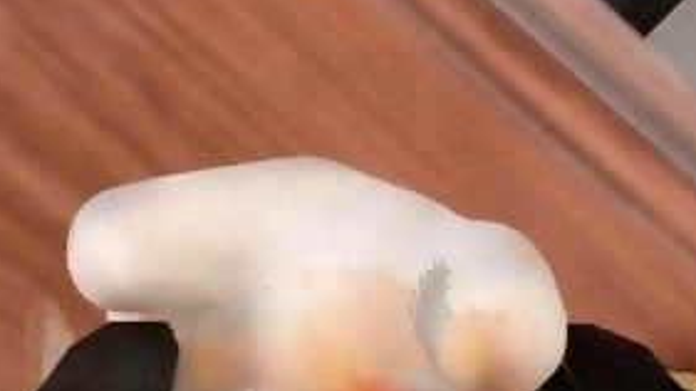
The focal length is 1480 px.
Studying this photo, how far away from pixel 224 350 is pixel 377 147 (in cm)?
7.1

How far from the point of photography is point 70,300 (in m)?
0.255

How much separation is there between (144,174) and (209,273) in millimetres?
76

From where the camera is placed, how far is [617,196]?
0.813ft

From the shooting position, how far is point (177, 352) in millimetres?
170

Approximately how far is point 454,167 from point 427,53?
2.0 centimetres

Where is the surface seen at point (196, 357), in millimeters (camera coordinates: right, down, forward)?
(-18, 20, 181)

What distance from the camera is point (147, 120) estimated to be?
0.241 meters

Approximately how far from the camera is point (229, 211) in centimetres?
17.3

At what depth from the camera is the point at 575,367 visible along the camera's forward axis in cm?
16.6

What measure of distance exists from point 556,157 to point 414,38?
3.1cm

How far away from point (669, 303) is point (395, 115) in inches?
2.31

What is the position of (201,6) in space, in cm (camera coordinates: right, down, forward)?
(-2.3, -3.0, 23.3)

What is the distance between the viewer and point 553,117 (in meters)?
0.242

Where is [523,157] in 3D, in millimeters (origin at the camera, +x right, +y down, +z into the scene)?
(29, -6, 245)

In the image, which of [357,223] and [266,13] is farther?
[266,13]

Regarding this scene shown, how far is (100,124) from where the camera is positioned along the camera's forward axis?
0.241m

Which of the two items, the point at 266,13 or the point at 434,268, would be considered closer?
the point at 434,268

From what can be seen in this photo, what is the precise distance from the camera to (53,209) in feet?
0.811

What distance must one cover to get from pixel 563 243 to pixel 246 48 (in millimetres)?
63

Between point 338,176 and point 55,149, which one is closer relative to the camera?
point 338,176
